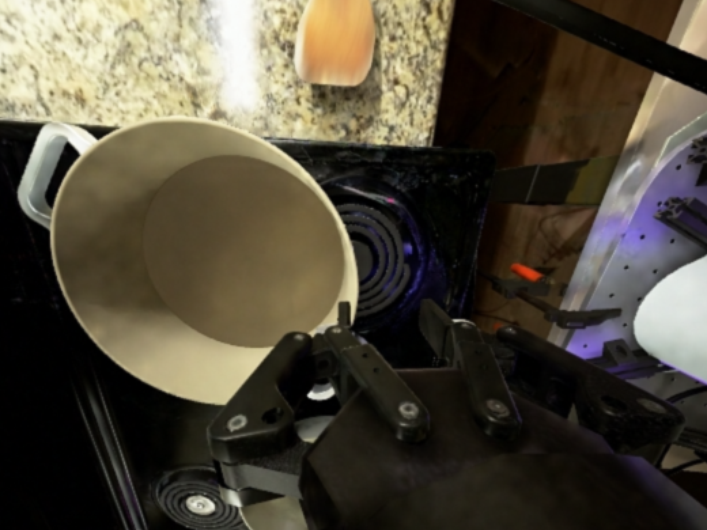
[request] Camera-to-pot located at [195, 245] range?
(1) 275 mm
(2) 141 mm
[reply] (1) 275 mm
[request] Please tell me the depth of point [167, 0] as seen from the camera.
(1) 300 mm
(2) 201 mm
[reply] (1) 300 mm
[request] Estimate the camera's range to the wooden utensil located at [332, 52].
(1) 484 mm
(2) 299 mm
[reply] (2) 299 mm
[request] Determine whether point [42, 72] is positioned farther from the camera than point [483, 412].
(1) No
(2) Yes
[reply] (2) Yes
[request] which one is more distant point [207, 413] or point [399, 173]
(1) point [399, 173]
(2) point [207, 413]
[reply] (2) point [207, 413]
